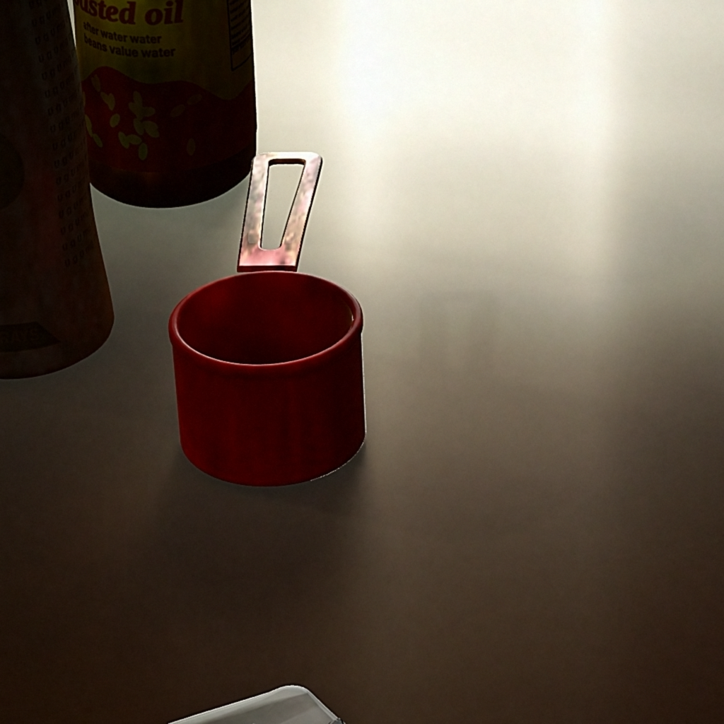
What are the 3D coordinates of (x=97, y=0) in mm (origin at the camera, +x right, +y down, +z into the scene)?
(-80, -109, 664)

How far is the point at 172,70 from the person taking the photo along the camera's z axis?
2.203 ft

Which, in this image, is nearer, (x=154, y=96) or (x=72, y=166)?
(x=72, y=166)

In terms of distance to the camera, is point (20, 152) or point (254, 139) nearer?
point (20, 152)

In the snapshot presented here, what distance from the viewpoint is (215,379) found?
21.70 inches

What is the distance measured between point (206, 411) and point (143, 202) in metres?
0.15

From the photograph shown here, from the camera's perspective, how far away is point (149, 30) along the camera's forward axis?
664mm

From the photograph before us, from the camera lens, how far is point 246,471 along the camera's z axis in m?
0.56

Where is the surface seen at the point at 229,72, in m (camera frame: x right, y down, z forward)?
(-0.041, -0.090, 0.683)

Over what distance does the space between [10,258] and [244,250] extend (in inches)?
2.48

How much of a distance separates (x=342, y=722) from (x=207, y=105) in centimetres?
27.5

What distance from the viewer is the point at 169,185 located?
2.270 feet

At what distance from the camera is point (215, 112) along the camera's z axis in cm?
68.5

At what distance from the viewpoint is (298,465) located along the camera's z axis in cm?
56.2

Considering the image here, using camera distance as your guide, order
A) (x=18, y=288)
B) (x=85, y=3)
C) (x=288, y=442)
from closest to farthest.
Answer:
(x=288, y=442), (x=18, y=288), (x=85, y=3)

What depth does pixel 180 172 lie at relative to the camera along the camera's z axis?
0.69 m

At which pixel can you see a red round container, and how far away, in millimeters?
(264, 380), 548 millimeters

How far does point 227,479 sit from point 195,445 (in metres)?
0.01
